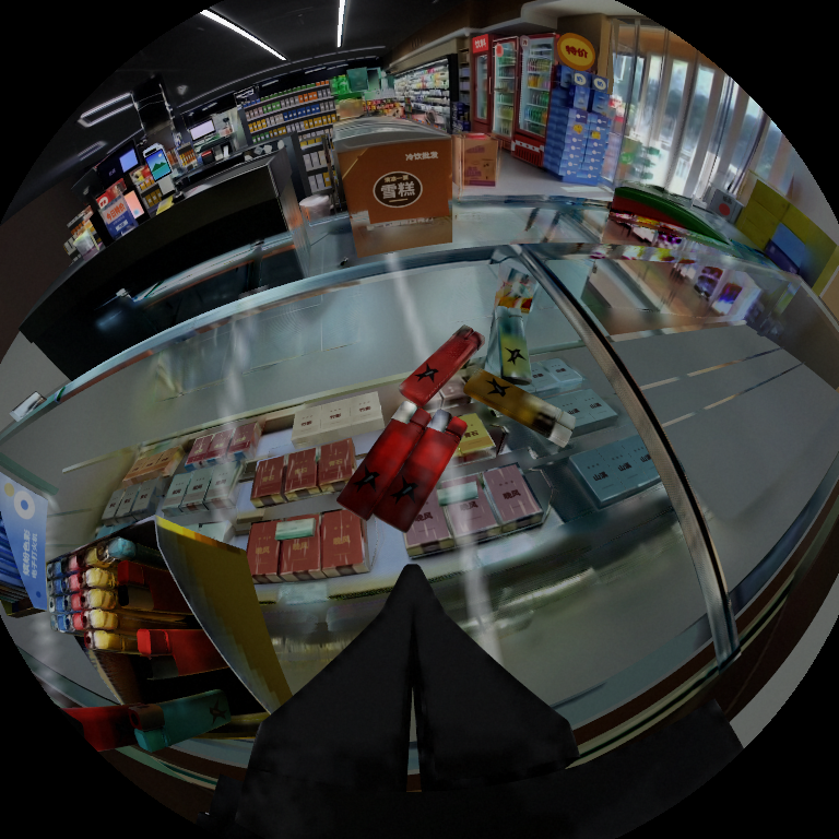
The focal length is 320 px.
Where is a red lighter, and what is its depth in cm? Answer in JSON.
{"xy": [412, 489], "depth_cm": 18.1}
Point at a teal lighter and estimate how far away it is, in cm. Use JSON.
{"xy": [214, 708], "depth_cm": 9.8}
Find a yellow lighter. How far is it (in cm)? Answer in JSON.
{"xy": [550, 428], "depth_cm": 19.6}
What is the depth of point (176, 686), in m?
0.110
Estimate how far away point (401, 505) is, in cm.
17.6
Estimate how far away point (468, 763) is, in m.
0.022
